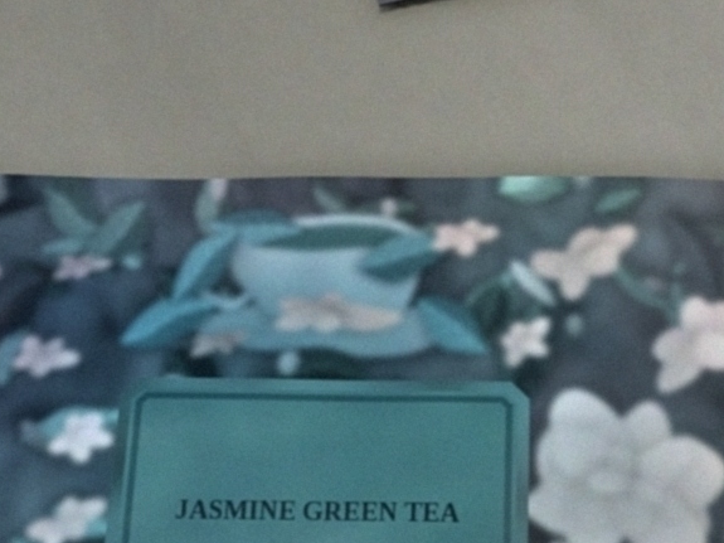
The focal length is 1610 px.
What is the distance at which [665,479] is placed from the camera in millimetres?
137

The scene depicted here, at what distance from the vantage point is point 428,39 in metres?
0.158

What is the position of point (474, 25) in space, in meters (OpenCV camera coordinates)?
(0.011, -0.024, 0.158)

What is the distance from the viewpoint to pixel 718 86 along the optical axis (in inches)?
6.11

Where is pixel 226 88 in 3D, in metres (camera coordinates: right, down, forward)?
(-0.013, -0.018, 0.156)

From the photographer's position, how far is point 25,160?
15.4 centimetres

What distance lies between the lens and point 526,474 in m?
0.135

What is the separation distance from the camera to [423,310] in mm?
143

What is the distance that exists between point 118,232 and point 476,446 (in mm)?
39

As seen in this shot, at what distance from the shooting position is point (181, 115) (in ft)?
0.510

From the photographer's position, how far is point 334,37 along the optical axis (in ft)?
0.519

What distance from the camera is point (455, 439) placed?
136 millimetres

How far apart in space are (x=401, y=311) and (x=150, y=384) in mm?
23

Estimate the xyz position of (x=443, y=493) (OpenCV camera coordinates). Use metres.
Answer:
(0.007, 0.018, 0.134)
